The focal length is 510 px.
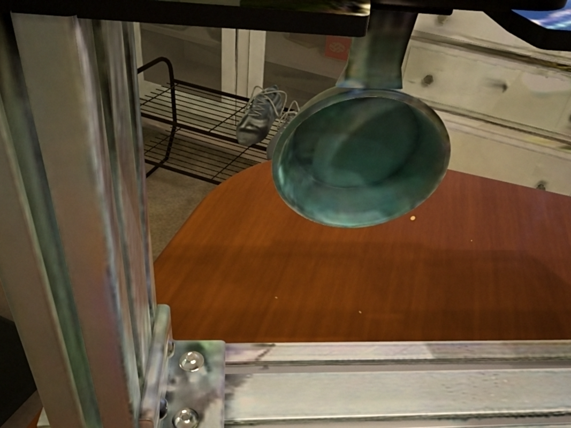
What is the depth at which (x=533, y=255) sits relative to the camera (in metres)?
0.478

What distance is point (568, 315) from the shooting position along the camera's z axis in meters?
0.420

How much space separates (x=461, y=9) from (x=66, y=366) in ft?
0.630

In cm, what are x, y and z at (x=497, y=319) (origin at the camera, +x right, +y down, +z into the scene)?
(17.3, 8.6, 41.0)

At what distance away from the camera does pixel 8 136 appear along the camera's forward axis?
0.144 meters

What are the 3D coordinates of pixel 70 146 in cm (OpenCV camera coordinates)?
(-6.0, -1.9, 14.5)

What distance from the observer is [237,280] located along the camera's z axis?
1.387ft

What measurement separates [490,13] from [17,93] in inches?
5.65

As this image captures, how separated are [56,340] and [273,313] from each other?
0.219m

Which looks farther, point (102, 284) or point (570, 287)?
point (570, 287)

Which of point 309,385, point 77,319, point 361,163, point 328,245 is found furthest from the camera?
point 328,245

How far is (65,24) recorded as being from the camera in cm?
12.4

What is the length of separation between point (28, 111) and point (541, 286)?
0.433 meters

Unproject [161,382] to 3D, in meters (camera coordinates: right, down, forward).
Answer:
(-0.064, 0.086, 0.262)

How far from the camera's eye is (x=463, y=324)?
1.324ft

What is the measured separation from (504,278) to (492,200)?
0.125 meters

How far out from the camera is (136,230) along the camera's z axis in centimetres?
21.9

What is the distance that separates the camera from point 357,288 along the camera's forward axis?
1.400 ft

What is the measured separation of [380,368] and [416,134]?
6.75 inches

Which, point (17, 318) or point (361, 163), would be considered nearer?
point (17, 318)

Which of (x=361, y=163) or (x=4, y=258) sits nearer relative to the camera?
(x=4, y=258)

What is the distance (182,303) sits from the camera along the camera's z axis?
39.8cm

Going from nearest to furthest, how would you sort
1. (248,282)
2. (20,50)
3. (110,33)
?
(20,50) → (110,33) → (248,282)
